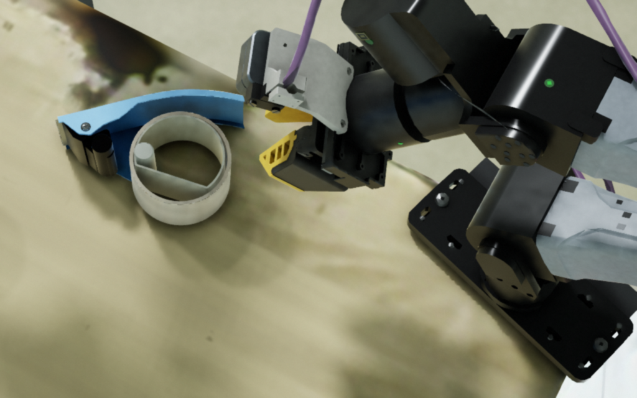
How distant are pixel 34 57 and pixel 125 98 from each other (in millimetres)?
90

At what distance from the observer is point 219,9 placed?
2.05 m

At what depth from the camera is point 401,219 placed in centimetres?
113.7

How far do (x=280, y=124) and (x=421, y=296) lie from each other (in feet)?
0.64

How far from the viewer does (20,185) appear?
1130 mm

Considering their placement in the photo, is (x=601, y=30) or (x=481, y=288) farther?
(x=601, y=30)

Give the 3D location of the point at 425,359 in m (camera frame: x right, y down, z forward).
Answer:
(0.087, 0.131, 1.093)

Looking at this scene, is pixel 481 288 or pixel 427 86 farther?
pixel 481 288

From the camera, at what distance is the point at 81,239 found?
1.11 meters

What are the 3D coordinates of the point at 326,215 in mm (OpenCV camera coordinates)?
(7, 14, 1135)

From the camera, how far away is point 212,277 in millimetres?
1109

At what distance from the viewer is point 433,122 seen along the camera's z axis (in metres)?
0.89

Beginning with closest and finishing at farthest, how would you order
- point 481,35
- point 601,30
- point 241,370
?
point 481,35
point 241,370
point 601,30

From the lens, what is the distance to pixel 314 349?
1.09 m

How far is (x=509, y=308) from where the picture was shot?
1.09 m

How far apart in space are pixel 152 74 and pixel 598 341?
44.3 cm

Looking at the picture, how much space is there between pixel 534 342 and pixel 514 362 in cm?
2.3
